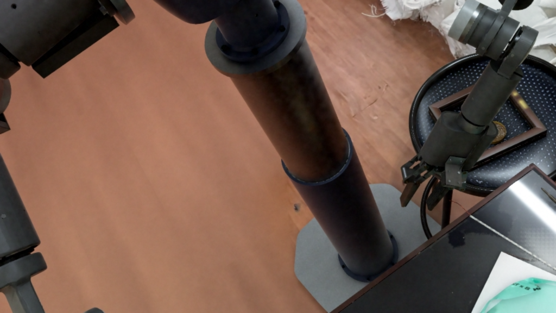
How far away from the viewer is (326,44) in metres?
2.52

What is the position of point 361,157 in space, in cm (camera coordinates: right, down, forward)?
(33.2, 0.5, 219.1)

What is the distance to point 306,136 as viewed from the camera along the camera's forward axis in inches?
44.66

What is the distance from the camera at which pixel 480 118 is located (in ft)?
2.60

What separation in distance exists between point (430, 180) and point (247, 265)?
779 mm

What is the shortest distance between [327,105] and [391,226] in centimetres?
96.7

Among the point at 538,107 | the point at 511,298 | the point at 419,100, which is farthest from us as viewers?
the point at 419,100

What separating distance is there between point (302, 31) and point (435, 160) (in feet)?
1.01

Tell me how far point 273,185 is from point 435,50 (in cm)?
88.4

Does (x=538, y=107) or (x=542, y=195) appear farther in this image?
(x=538, y=107)

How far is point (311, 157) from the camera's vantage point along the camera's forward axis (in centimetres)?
120.3

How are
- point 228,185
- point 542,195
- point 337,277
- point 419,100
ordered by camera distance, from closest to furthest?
1. point 542,195
2. point 419,100
3. point 337,277
4. point 228,185

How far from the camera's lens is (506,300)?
0.88m

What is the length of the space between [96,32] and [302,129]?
0.49 metres

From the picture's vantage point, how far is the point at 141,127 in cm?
262.8

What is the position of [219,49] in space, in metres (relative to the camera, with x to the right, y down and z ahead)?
(-0.103, -0.189, 0.973)

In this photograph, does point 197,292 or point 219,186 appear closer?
point 197,292

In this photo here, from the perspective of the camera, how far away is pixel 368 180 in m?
2.14

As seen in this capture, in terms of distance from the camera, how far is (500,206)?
958mm

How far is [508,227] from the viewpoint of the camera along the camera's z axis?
93.7cm

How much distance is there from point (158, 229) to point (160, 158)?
34.9 cm

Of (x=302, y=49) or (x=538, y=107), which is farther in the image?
(x=538, y=107)

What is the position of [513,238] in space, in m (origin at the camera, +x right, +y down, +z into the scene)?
(0.395, 0.138, 0.926)
